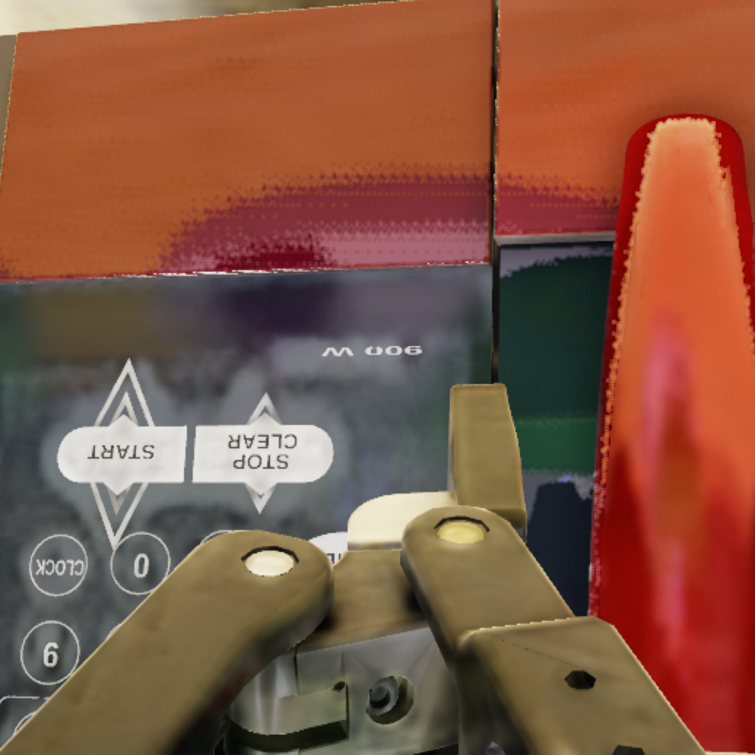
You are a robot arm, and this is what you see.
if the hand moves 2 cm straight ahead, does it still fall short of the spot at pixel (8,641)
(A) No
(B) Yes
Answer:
B
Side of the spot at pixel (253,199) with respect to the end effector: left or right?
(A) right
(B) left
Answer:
B
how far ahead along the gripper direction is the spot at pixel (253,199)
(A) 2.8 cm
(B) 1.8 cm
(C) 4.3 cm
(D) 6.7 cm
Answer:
D
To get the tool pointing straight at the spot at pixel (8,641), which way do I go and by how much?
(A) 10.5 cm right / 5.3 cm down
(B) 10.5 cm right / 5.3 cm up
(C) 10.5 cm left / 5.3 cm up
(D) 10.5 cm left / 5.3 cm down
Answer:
D
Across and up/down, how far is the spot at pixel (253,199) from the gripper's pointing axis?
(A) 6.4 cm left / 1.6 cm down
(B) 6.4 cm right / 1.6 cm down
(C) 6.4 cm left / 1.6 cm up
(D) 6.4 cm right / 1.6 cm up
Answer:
C
